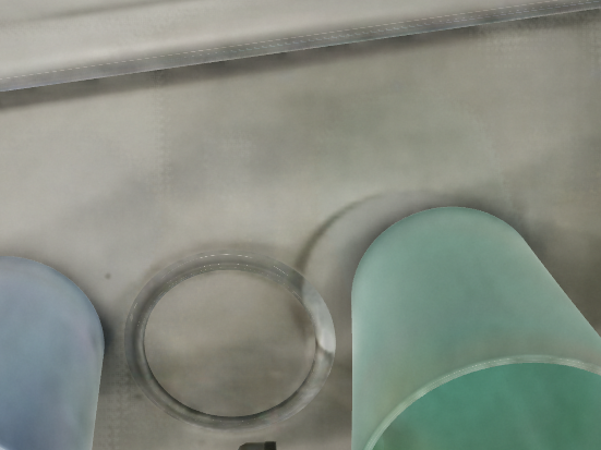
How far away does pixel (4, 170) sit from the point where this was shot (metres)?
I'd estimate 0.192 metres.
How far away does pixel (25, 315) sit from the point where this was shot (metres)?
I'd estimate 0.177 metres.
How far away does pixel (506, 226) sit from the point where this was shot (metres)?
I'd estimate 0.195 metres.
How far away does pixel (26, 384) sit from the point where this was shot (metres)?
I'd estimate 0.158 metres.
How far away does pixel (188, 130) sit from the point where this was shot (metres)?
I'd estimate 0.190 metres.
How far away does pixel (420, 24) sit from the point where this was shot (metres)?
I'd estimate 0.114 metres.
